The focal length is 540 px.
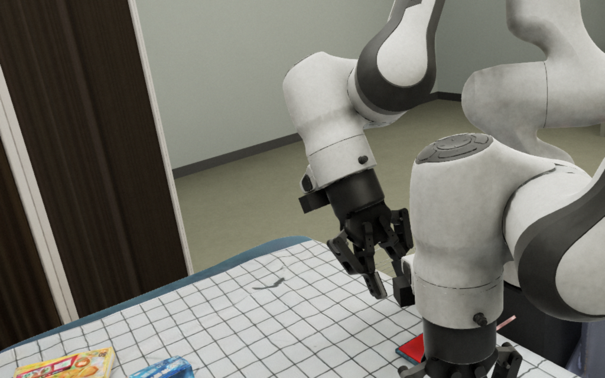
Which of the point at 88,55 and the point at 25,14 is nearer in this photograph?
the point at 25,14

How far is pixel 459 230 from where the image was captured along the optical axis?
48.6cm

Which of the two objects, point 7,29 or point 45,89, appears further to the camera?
point 45,89

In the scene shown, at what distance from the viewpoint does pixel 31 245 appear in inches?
44.83

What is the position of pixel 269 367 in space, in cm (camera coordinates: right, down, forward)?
(-5.3, 28.5, 86.5)

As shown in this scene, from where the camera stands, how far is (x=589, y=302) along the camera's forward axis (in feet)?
1.312

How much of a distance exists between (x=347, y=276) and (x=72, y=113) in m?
0.733

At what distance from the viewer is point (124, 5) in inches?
56.99

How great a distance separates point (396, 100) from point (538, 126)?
34.6 cm

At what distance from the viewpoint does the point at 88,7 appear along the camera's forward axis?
1310 mm

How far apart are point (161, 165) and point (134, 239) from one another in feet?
0.825

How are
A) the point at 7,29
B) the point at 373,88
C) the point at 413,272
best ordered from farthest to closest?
the point at 7,29 → the point at 373,88 → the point at 413,272

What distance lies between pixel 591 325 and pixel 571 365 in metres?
0.118

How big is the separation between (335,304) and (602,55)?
0.610 metres

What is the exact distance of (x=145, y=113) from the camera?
153.3 centimetres

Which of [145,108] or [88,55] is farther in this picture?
[145,108]

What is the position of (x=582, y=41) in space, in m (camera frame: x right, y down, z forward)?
(0.435, -0.229, 0.838)

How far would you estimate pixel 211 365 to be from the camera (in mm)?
886

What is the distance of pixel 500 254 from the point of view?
0.516 m

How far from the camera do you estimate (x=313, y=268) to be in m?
1.143

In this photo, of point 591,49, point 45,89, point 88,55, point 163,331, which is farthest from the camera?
point 88,55

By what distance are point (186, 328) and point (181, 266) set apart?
74.9cm

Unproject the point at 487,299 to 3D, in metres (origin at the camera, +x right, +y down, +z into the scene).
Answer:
(0.176, 0.105, 0.514)
